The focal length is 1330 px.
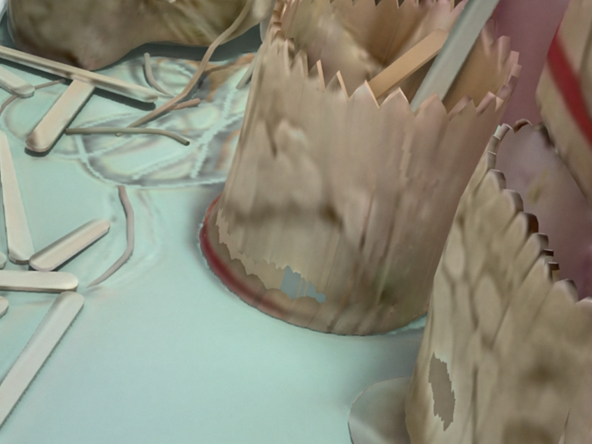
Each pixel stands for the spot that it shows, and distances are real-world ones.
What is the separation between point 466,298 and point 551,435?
0.052m

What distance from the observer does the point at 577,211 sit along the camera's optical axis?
43.5 cm

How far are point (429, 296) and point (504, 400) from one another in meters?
0.142

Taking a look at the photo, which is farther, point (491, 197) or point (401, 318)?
point (401, 318)

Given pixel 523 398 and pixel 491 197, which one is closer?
pixel 523 398

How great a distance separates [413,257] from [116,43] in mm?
209

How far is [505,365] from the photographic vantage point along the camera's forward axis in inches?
14.02

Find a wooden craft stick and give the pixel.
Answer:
(51, 336)

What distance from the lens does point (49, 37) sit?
0.597 metres

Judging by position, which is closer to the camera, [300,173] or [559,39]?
[559,39]

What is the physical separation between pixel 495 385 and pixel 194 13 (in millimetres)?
311

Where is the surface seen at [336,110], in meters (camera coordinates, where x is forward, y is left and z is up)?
(0.440, -0.014, 0.037)

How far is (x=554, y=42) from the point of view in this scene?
1.325 feet

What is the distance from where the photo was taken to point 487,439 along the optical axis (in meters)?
0.368

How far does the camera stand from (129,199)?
0.524 m

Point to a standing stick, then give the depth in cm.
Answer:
(417, 51), 50.5 cm

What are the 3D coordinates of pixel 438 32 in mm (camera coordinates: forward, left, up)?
(502, -54, 71)

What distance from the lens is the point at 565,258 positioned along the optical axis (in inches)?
17.51

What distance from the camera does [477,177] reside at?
1.265 feet
